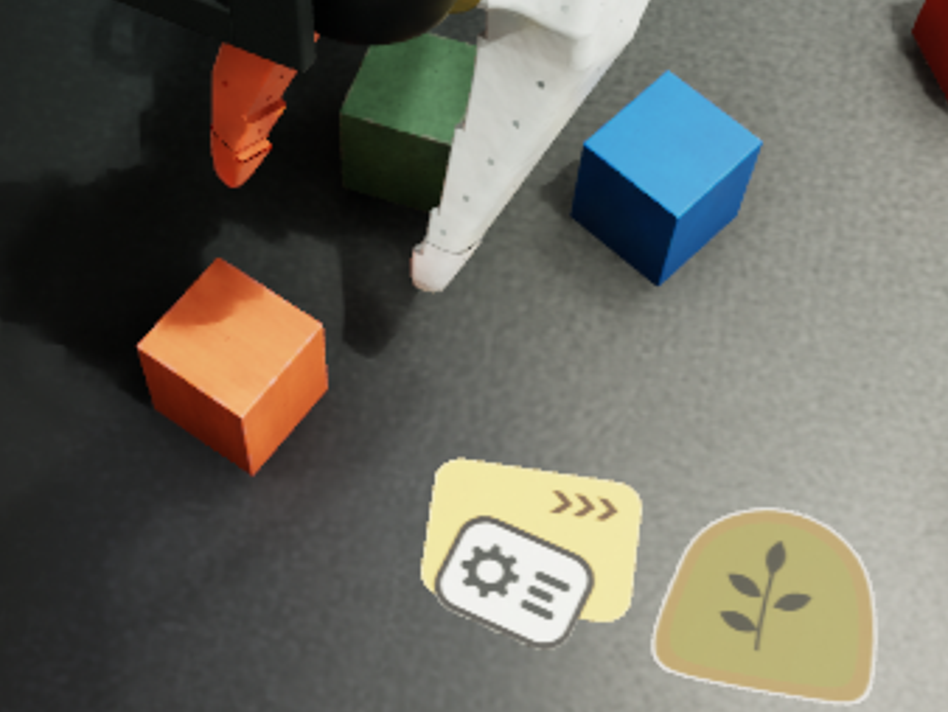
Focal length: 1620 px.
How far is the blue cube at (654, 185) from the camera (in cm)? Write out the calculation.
True span ≈ 4.1 cm
Edges: (605, 246), (717, 108)
Apparent span = √((717 − 605)² + (246 − 108)²) = 178 px
Distance from the camera = focal length × true span ÷ apparent span = 1620 × 4.1 ÷ 178 = 37.3 cm
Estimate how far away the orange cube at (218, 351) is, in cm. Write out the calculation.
True span ≈ 4.0 cm
Edges: (168, 314), (302, 415)
Apparent span = √((302 − 168)² + (415 − 314)²) = 168 px
Distance from the camera = focal length × true span ÷ apparent span = 1620 × 4.0 ÷ 168 = 38.6 cm
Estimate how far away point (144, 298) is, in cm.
39.3
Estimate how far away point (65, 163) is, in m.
0.41
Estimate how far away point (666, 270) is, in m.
0.38
